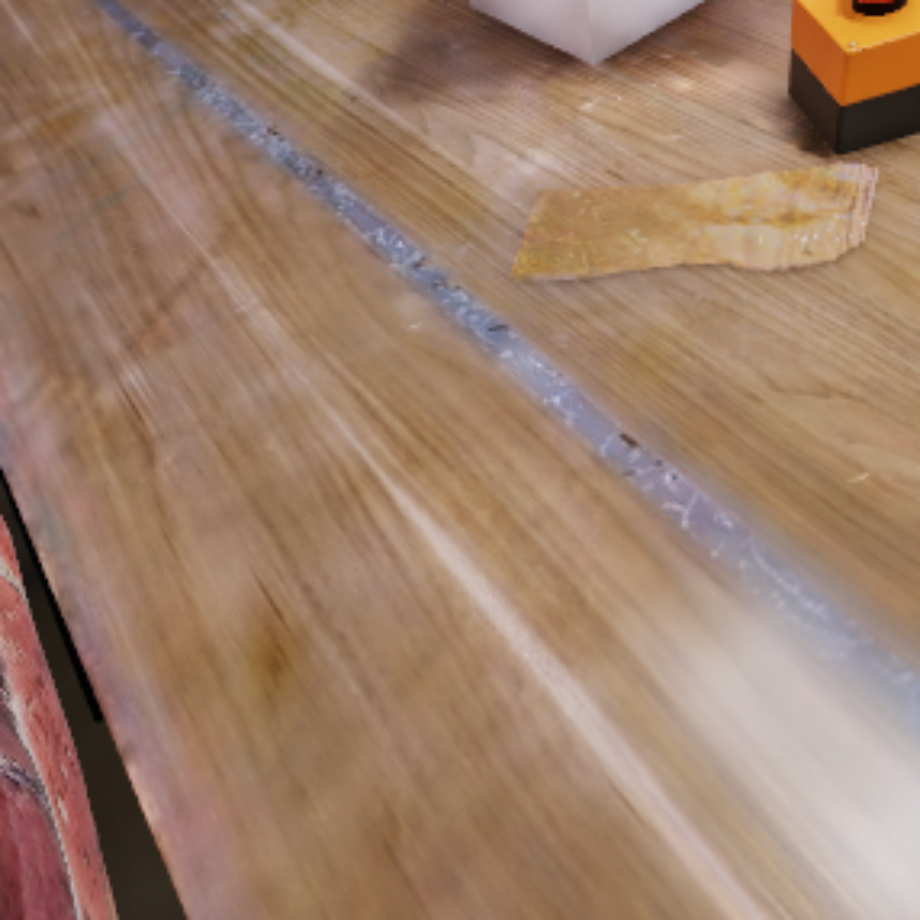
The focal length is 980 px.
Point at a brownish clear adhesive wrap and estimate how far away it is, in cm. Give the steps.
Position in the image: (809, 197)
Opposite edges: (521, 243), (868, 210)
Size in pixels = √((868 − 521)² + (243 − 210)²) = 349 px
Actual size ≈ 19.1 cm
Distance from the camera = focal length × actual size / size in pixels = 980 × 19.1 / 349 = 53.6 cm
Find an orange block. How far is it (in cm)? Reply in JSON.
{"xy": [860, 36], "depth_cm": 52.7}
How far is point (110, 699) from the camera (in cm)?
45.0
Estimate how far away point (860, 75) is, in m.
0.532
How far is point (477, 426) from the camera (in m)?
0.504
